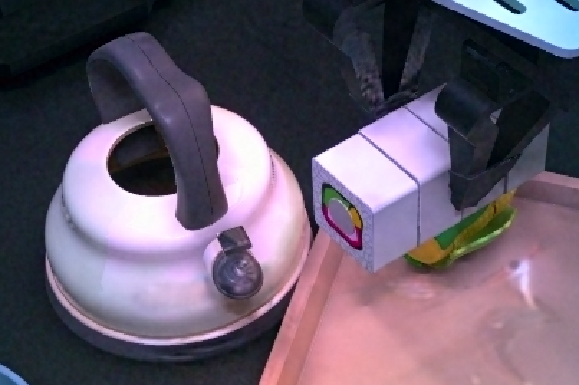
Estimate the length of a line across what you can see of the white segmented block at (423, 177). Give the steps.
Real span: about 5.0 cm
Opposite edges: (390, 113), (449, 226)
Span in the image = sqrt((449 - 390)^2 + (226 - 113)^2) = 127 px
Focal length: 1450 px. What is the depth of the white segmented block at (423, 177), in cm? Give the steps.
Depth = focal length * real span / span in the image = 1450 * 5.0 / 127 = 57.1 cm
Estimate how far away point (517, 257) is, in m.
0.67
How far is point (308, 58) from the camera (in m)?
0.79
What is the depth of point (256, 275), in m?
0.59
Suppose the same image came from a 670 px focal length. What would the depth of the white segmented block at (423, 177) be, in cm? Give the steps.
Depth = focal length * real span / span in the image = 670 * 5.0 / 127 = 26.4 cm
